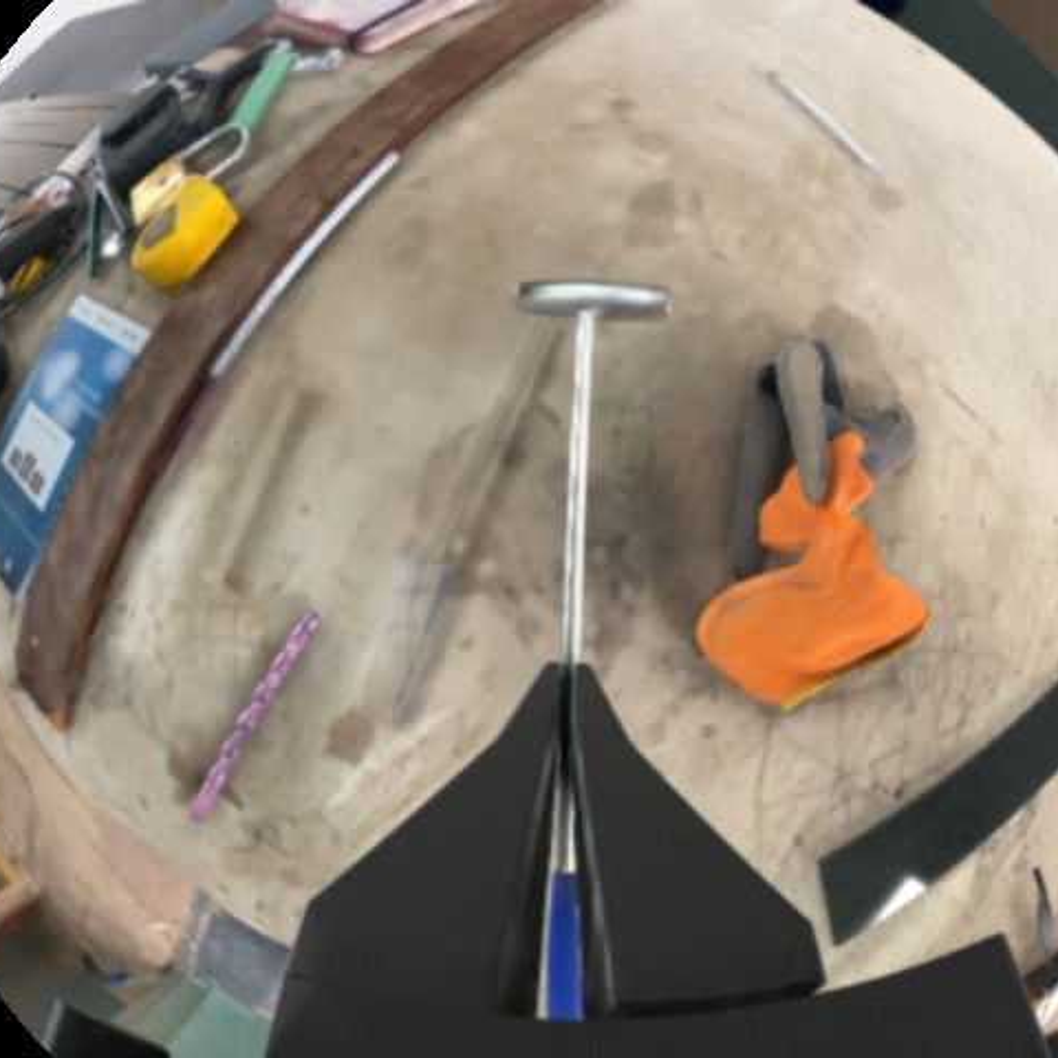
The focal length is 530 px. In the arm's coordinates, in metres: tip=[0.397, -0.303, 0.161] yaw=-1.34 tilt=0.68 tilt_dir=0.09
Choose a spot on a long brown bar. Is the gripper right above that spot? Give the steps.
Long brown bar: pixel (93, 565)
Spot straight below the gripper: (540, 655)
Gap right in the image ≈ -0.230 m
Gap up in the image ≈ 0.019 m
Image right, in the arm's axes = (cos(yaw), sin(yaw)) = (cos(-1.34), sin(-1.34)) = (0.229, -0.973)
Image up, in the arm's axes = (-sin(yaw), cos(yaw)) = (0.973, 0.229)
Move = gap right × image right + gap up × image up = -0.230 × (0.229, -0.973) + 0.019 × (0.973, 0.229) = (-0.034, 0.228) m
Goal = tip + move = (0.397, -0.303) + (-0.034, 0.228) = (0.363, -0.075) m
Length of the move = √((-0.034)² + 0.228²) = 0.231 m
Lined up (within 0.02 m)? 0.231 ≥ 0.02, so no
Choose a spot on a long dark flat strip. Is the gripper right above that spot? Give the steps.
Long dark flat strip: pixel (1006, 770)
Spot straight below the gripper: (540, 655)
Gap right in the image ≈ 0.292 m
Gap up in the image ≈ -0.086 m
Image right, in the arm's axes = (cos(yaw), sin(yaw)) = (cos(-1.34), sin(-1.34)) = (0.229, -0.973)
Image up, in the arm's axes = (-sin(yaw), cos(yaw)) = (0.973, 0.229)
Move = gap right × image right + gap up × image up = 0.292 × (0.229, -0.973) + (-0.086) × (0.973, 0.229) = (-0.017, -0.304) m
Goal = tip + move = (0.397, -0.303) + (-0.017, -0.304) = (0.380, -0.607) m
Length of the move = √((-0.017)² + (-0.304)²) = 0.304 m
Lined up (within 0.02 m)? 0.304 ≥ 0.02, so no
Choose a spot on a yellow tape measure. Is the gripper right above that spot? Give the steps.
Yellow tape measure: pixel (170, 272)
Spot straight below the gripper: (540, 655)
Gap right in the image ≈ -0.227 m
Gap up in the image ≈ 0.183 m
Image right, in the arm's axes = (cos(yaw), sin(yaw)) = (cos(-1.34), sin(-1.34)) = (0.229, -0.973)
Image up, in the arm's axes = (-sin(yaw), cos(yaw)) = (0.973, 0.229)
Move = gap right × image right + gap up × image up = -0.227 × (0.229, -0.973) + 0.183 × (0.973, 0.229) = (0.126, 0.263) m
Goal = tip + move = (0.397, -0.303) + (0.126, 0.263) = (0.523, -0.040) m
Length of the move = √(0.126² + 0.263²) = 0.292 m
Lined up (within 0.02 m)? 0.292 ≥ 0.02, so no
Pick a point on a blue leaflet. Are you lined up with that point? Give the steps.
Blue leaflet: pixel (29, 457)
Spot straight below the gripper: (540, 655)
Gap right in the image ≈ -0.318 m
Gap up in the image ≈ 0.076 m
Image right, in the arm's axes = (cos(yaw), sin(yaw)) = (cos(-1.34), sin(-1.34)) = (0.229, -0.973)
Image up, in the arm's axes = (-sin(yaw), cos(yaw)) = (0.973, 0.229)
Move = gap right × image right + gap up × image up = -0.318 × (0.229, -0.973) + 0.076 × (0.973, 0.229) = (0.001, 0.327) m
Goal = tip + move = (0.397, -0.303) + (0.001, 0.327) = (0.398, 0.024) m
Length of the move = √(0.001² + 0.327²) = 0.327 m
Lined up (within 0.02 m)? 0.327 ≥ 0.02, so no
